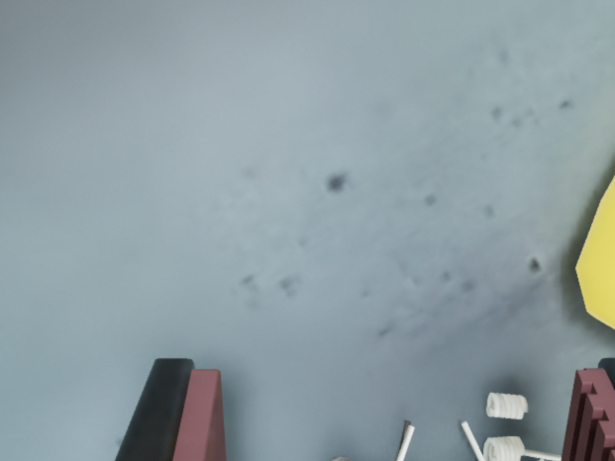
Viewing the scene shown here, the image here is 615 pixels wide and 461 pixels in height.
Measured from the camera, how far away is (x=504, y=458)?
13.3 centimetres

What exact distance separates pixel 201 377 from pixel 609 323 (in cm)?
6.5

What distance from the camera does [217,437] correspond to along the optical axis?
0.298 ft

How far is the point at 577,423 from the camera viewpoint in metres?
0.09

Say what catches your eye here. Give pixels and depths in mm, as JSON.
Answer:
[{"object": "spring", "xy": [500, 448], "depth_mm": 133}]

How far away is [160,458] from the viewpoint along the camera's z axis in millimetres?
80

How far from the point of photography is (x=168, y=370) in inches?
3.60

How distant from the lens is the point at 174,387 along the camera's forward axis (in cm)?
8.9

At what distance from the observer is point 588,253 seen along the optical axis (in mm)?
123

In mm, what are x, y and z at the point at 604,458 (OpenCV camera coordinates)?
(29, 22, 85)

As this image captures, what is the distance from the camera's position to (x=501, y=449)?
0.436 feet

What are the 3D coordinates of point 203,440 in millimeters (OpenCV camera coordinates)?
(-10, 20, 83)
